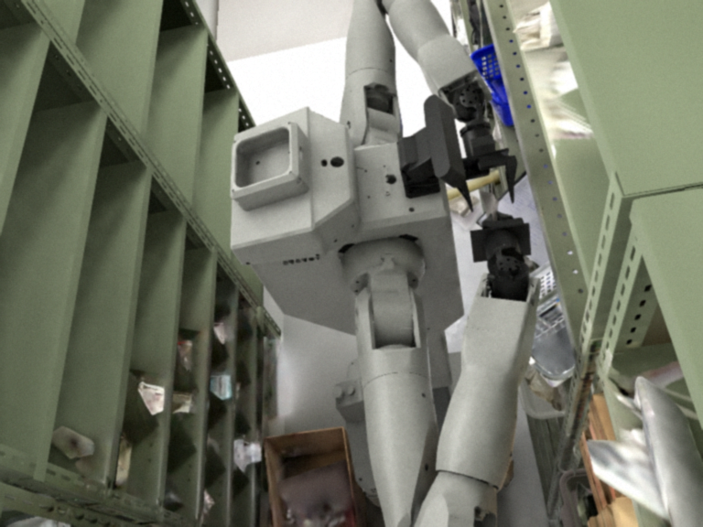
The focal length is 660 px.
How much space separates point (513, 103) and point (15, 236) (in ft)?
3.78

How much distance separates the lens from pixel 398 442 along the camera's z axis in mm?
989

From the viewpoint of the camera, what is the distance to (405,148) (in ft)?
3.69

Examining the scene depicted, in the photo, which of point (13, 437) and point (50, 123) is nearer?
point (13, 437)

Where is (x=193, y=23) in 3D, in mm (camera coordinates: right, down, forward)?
(-636, -968, 2655)

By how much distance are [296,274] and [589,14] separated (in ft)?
2.33

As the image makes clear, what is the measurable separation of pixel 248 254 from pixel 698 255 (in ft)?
2.39

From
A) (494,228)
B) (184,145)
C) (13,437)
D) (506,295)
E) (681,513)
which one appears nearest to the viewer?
(681,513)

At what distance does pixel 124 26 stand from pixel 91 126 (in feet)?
2.19

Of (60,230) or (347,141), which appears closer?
(347,141)

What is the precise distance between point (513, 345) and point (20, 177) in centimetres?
126.6

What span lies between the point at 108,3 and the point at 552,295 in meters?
1.77

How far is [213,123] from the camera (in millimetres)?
2866

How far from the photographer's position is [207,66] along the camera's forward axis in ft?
9.34

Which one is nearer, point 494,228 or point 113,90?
point 494,228

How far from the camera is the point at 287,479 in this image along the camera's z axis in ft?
8.22

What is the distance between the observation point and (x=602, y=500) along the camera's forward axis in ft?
3.75

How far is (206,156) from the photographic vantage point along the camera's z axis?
2.78 meters

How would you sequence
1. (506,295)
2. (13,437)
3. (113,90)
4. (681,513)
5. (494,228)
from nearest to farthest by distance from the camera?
(681,513)
(506,295)
(494,228)
(13,437)
(113,90)

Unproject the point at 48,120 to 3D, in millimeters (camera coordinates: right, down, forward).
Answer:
(-777, -368, 1691)

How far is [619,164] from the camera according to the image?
2.148 feet

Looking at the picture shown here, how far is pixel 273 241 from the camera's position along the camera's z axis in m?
1.09

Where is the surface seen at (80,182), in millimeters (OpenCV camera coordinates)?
(-641, -191, 1555)
